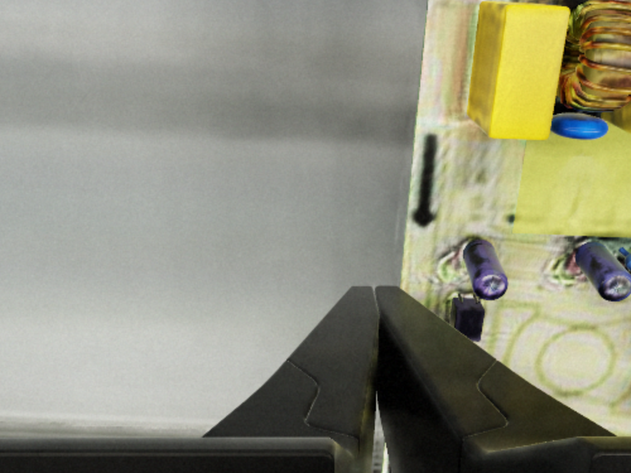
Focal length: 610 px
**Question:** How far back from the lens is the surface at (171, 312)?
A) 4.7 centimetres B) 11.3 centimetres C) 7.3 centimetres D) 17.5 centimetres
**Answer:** D

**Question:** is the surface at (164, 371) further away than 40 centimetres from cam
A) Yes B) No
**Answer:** B

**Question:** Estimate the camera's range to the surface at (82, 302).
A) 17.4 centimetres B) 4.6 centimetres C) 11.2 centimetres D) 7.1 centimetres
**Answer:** A

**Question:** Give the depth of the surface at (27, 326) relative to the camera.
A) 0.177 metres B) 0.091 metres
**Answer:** A

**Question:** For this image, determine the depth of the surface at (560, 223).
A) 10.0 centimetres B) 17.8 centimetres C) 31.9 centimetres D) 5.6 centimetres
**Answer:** A

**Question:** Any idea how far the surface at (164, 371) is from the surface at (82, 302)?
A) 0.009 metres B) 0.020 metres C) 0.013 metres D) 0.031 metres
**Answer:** D

